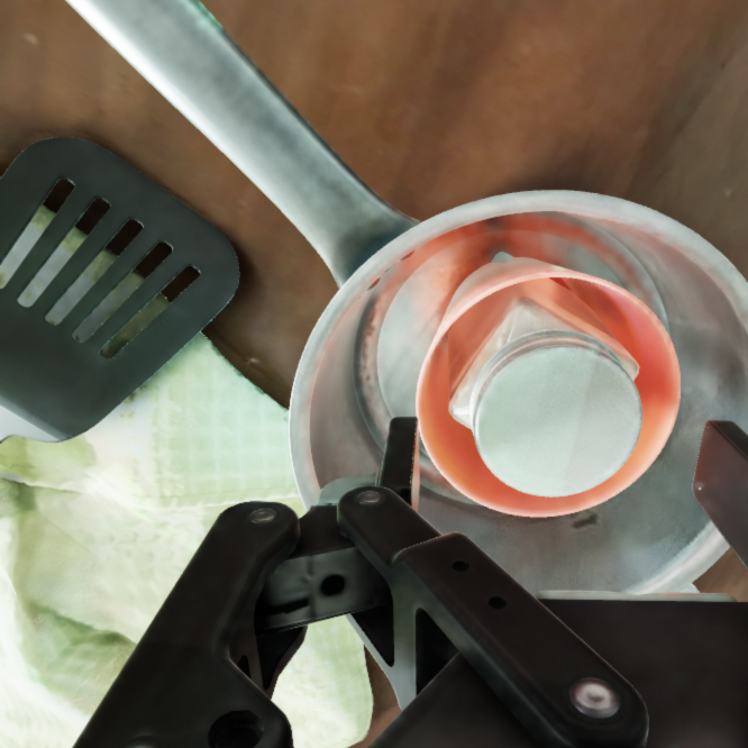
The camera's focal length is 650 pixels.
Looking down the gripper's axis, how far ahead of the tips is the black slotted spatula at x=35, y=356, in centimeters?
5.8 cm.
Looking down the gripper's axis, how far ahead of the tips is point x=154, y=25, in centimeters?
1.4 cm.
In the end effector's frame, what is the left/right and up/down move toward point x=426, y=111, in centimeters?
Left 3.6 cm, then up 8.1 cm.
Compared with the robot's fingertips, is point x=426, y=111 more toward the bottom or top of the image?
Top.
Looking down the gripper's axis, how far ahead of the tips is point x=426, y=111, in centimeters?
10.9 cm.
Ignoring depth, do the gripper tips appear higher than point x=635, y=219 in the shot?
No.
